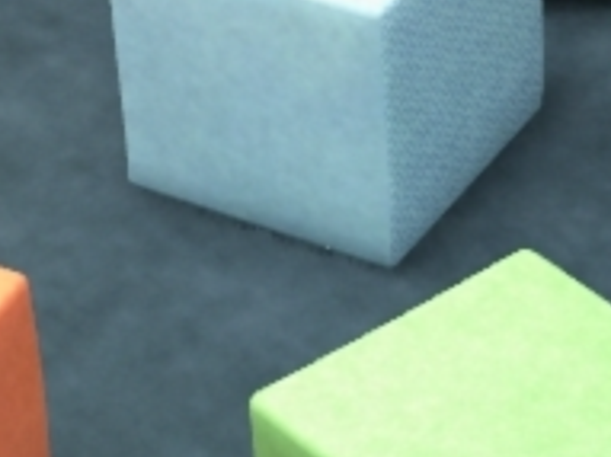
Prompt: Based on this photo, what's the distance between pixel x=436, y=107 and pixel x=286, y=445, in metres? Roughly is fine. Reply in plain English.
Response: The direct distance between pixel x=436, y=107 and pixel x=286, y=445 works out to 0.16 m.

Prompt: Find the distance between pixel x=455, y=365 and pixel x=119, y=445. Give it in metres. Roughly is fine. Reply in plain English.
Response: Measured in 3D, the distance from pixel x=455, y=365 to pixel x=119, y=445 is 0.12 m.

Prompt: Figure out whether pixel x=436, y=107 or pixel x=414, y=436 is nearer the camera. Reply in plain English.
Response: Out of pixel x=414, y=436 and pixel x=436, y=107, closest to the camera is pixel x=414, y=436.

